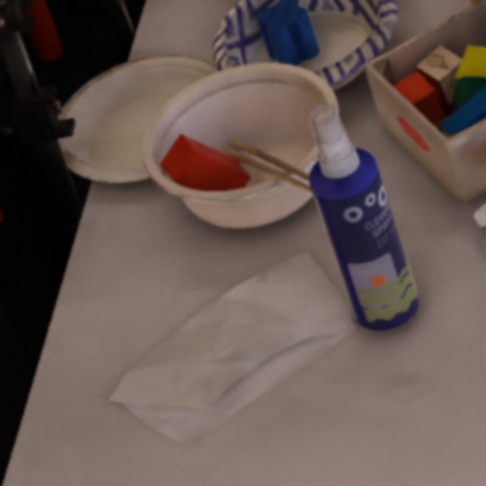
Input: teleop here, will the blue spray bottle located at (368, 226) fit between the pads at 0.04 m open? Reply YES or NO.
Output: NO
Input: Please give distance of the thin white sheet located at (295, 326) from the blue spray bottle located at (368, 226). Give it in meters.
Output: 0.13
Input: Find the depth of the blue spray bottle located at (368, 226). Give it in meters.
Output: 2.71
Input: Need depth of the thin white sheet from the camera. Give it in meters.
Output: 2.80
